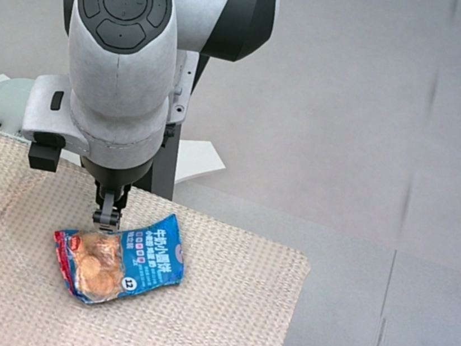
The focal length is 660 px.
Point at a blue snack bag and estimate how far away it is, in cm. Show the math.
Position in the image: (105, 260)
Edges: (60, 269), (181, 251)
Apparent size = √((181 − 60)² + (269 − 251)²) = 122 px
True size ≈ 17.4 cm
Depth = focal length × true size / apparent size = 660 × 17.4 / 122 = 94.1 cm
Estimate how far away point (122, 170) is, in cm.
63.1
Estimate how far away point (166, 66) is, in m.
0.505
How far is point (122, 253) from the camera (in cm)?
92.2
